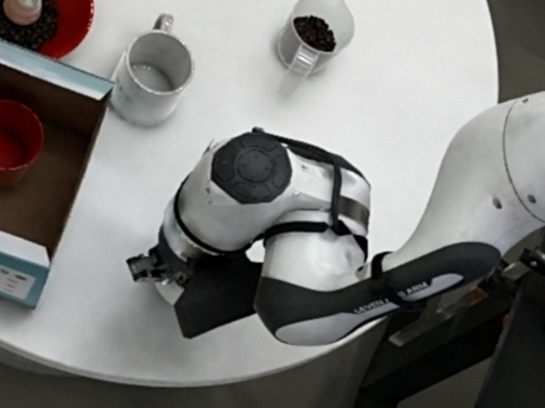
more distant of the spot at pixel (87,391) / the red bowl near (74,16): The spot at pixel (87,391).
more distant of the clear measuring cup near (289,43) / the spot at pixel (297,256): The clear measuring cup near (289,43).
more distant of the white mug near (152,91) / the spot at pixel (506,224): The white mug near (152,91).
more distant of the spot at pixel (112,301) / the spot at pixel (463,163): The spot at pixel (112,301).
